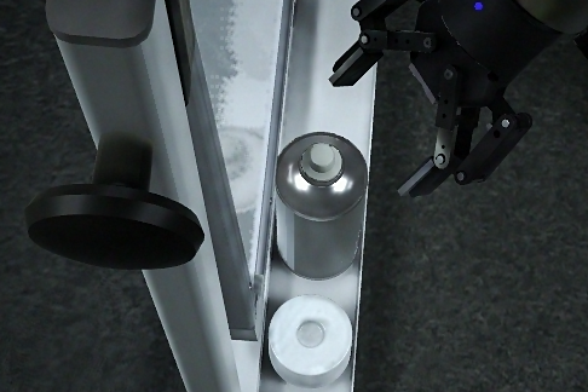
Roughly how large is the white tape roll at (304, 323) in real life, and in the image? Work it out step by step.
True size ~ 7.3 cm
Edges: (310, 294), (310, 388)
Size in pixels = 388 - 294 = 94 px
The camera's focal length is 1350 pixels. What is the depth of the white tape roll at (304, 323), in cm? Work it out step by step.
Depth = focal length * true size / size in pixels = 1350 * 7.3 / 94 = 104.8 cm
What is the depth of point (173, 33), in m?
0.399
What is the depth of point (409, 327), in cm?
175.1
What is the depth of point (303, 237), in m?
0.982
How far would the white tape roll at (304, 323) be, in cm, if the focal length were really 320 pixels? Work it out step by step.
Depth = focal length * true size / size in pixels = 320 * 7.3 / 94 = 24.9 cm
